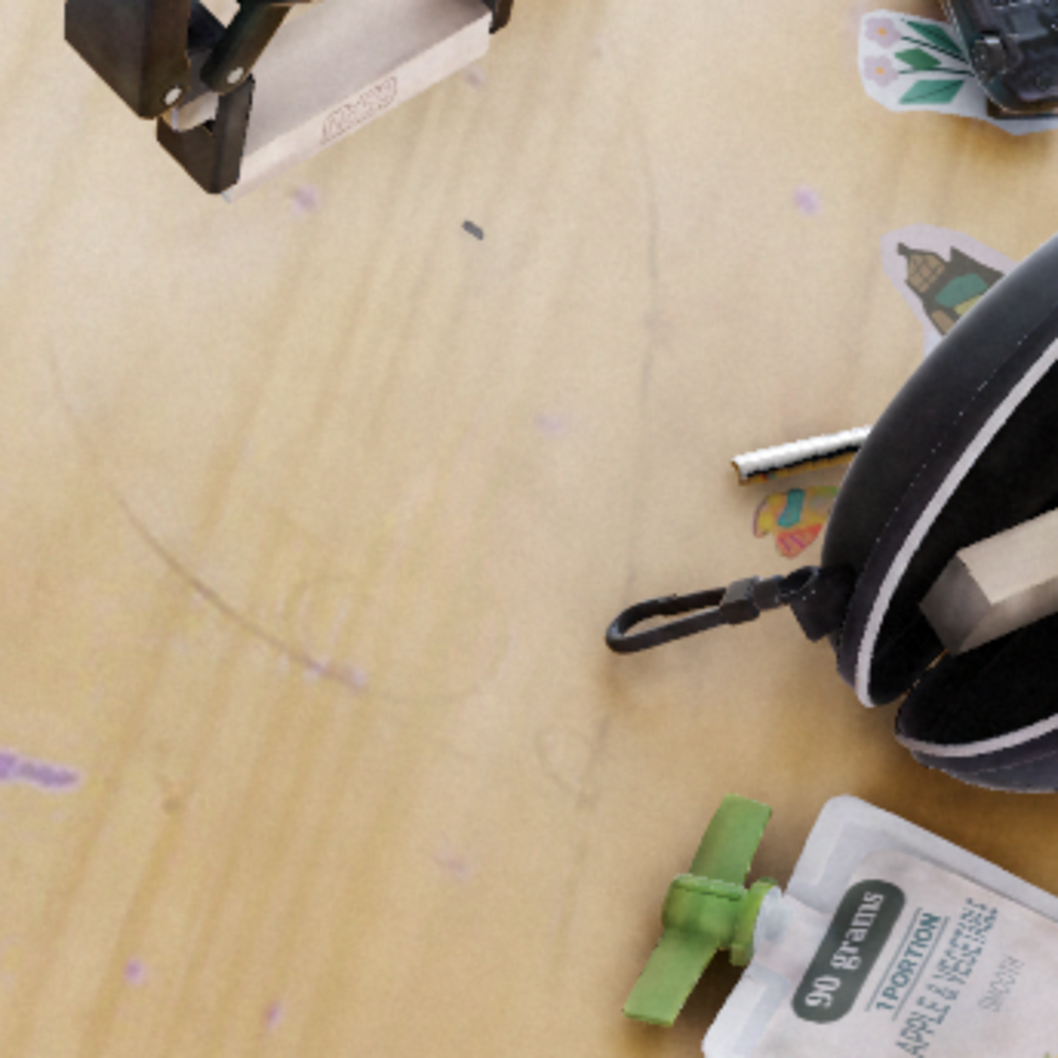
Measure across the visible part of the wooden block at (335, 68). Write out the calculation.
Physical span ≈ 2.8 cm
Edge pixels: (302, 12), (368, 122)
Span in the image = √((368 − 302)² + (122 − 12)²) = 128 px
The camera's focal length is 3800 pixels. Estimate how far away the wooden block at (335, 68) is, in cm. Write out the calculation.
Distance = focal length × physical span ÷ span in the image = 3800 × 2.8 ÷ 128 = 83.1 cm
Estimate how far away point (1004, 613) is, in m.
0.84
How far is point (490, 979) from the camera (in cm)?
82.1
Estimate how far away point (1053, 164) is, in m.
0.93
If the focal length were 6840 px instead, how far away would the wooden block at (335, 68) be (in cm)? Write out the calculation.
Distance = focal length × physical span ÷ span in the image = 6840 × 2.8 ÷ 128 = 149.6 cm
